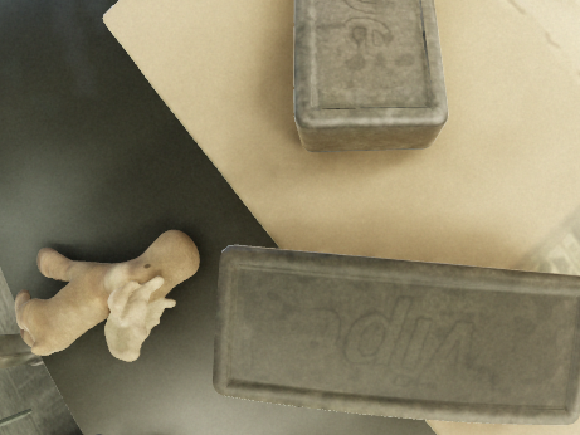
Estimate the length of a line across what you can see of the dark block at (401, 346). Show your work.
Actual span ≈ 5.0 cm
Endpoints: (395, 417), (409, 260)
Apparent span = √((409 − 395)² + (417 − 260)²) = 158 px
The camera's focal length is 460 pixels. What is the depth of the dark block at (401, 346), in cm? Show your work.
Depth = focal length × actual span ÷ apparent span = 460 × 5.0 ÷ 158 = 14.6 cm
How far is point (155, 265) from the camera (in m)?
0.38
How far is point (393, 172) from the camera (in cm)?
17.3
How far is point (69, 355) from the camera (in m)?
0.43
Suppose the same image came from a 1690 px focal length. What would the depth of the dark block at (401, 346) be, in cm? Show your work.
Depth = focal length × actual span ÷ apparent span = 1690 × 5.0 ÷ 158 = 53.5 cm
